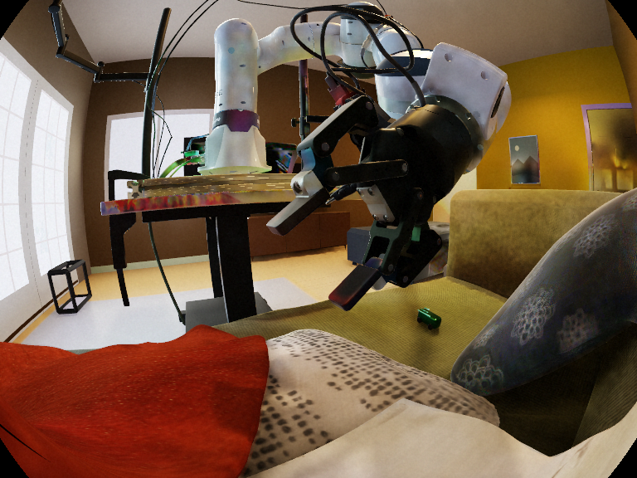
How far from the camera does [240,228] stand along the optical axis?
0.713 metres

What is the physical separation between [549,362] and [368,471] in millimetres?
248

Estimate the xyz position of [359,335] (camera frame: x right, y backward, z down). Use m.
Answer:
(0.080, -0.476, 0.188)

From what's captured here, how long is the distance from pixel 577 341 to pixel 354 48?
69.8 centimetres

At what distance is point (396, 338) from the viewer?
46.6 cm

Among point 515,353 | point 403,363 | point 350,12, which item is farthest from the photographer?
point 403,363

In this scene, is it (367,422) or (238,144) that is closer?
(367,422)

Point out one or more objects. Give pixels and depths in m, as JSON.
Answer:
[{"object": "green toy", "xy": [430, 317], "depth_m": 0.489}]

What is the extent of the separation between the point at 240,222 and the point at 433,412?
67.9 centimetres

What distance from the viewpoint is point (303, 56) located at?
0.574 m

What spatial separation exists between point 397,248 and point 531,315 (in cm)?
22.3

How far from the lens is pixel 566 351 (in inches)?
6.36

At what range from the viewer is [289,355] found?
0.213 m

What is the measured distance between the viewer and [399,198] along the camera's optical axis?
18.0 cm

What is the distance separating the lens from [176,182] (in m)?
0.470

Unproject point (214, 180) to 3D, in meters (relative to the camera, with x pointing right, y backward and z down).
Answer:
(-0.220, -0.508, -0.124)

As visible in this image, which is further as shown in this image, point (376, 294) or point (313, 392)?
point (376, 294)

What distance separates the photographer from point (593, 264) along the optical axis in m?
0.161
